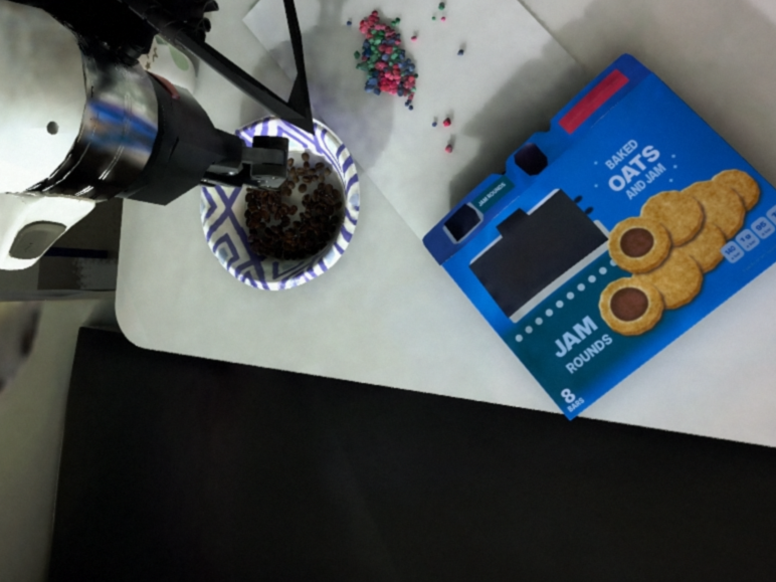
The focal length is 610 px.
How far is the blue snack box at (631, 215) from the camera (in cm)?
40.5
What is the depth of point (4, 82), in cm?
24.0
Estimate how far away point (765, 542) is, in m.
0.642
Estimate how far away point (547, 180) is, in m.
0.433
